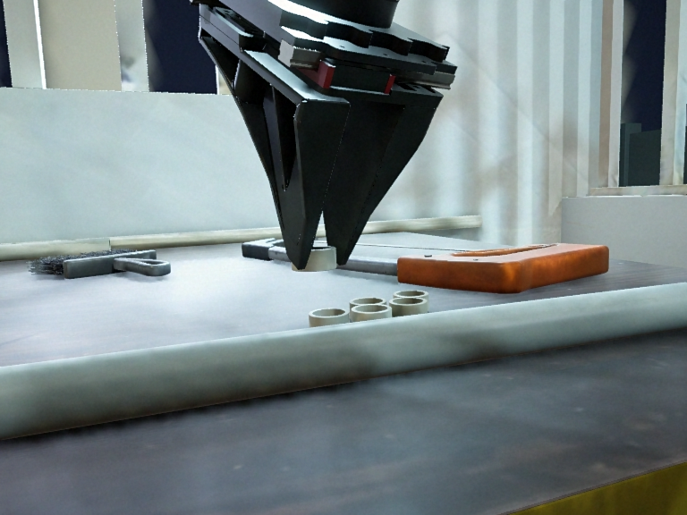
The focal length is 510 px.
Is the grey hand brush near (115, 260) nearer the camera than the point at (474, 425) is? No.
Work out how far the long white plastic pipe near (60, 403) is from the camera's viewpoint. ~6.0 inches.
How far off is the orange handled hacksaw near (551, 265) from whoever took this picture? ~13.9 inches.
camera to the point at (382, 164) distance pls ~8.4 inches.
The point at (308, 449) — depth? ~5.6 inches.
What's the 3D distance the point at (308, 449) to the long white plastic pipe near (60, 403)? ~3.0 inches.
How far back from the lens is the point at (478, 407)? ~6.6 inches.
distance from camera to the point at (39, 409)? ~5.9 inches.
